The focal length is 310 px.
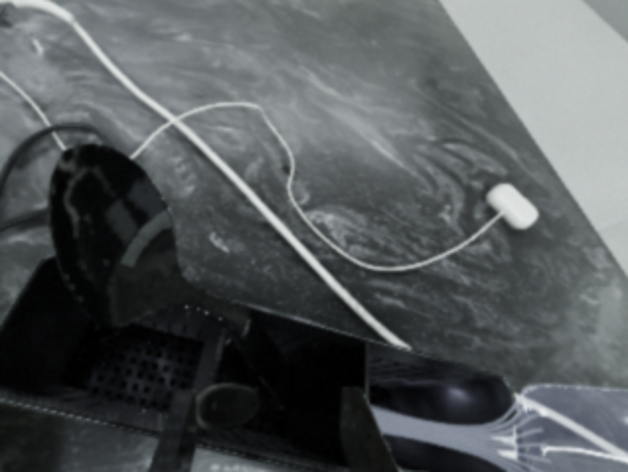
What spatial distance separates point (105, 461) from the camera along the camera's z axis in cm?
18.9

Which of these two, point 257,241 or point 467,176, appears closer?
point 257,241

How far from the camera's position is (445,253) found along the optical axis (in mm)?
388

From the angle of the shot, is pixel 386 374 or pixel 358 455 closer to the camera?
pixel 358 455

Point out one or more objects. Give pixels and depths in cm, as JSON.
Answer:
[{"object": "black spoon", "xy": [129, 251], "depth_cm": 12.3}, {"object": "white charging case", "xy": [520, 210], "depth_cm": 44.8}]

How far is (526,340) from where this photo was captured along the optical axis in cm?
38.4

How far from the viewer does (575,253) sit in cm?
48.9

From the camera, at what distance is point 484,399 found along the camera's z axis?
0.214 meters

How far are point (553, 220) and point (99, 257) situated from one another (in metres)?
0.566

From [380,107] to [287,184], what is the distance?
0.226m

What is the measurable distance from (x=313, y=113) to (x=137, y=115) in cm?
22.1

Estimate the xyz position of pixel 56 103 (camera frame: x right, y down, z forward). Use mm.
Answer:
(-268, -137, 262)

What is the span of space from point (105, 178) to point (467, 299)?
366mm

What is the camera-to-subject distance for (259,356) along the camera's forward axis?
0.556ft

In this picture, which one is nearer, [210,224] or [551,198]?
[210,224]

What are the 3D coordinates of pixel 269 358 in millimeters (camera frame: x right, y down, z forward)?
(-30, 67, 183)

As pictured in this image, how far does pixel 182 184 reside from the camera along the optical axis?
0.942 feet

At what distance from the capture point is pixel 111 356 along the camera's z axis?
0.687ft
